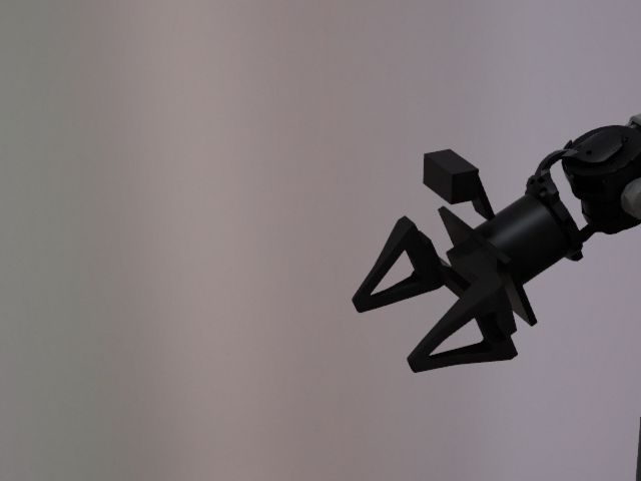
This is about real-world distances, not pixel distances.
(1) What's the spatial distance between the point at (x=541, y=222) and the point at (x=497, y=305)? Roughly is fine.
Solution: 3 inches.
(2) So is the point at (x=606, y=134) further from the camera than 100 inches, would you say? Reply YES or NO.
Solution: NO.
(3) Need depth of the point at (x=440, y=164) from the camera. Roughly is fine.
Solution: 40 inches.
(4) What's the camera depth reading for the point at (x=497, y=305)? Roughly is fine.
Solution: 40 inches.
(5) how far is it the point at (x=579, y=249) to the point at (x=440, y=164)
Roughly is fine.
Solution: 6 inches.
